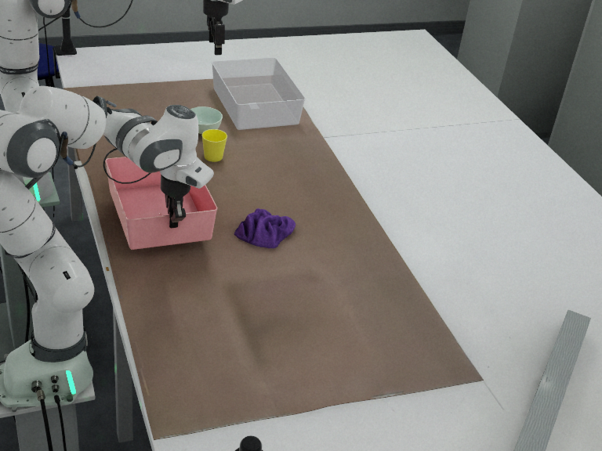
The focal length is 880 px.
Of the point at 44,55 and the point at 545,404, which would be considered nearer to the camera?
the point at 545,404

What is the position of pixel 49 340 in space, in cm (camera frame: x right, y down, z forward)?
(-56.4, 26.0, 198.6)

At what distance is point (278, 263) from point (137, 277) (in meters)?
0.38

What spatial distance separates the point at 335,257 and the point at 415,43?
1537mm

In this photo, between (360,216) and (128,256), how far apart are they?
2.264ft

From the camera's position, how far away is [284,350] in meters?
2.11

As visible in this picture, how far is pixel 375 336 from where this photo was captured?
7.160 ft

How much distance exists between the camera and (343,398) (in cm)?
200.1

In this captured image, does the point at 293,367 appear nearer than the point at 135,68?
Yes

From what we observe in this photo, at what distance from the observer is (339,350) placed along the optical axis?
212.9 centimetres

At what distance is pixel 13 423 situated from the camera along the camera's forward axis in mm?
2793

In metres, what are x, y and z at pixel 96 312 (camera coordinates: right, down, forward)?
(-0.752, 0.318, 3.247)

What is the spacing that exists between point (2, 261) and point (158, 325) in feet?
3.02

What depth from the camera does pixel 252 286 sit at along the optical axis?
228.9 cm

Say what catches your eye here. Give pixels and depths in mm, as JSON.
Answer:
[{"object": "yellow cup", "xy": [219, 137], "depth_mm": 2770}, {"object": "purple cloth", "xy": [266, 232], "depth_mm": 2422}, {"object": "clear box", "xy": [249, 104], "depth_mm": 2869}]

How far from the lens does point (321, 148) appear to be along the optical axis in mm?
2888

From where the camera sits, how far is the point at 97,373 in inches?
118.27

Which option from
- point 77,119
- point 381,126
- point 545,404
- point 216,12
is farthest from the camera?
point 381,126
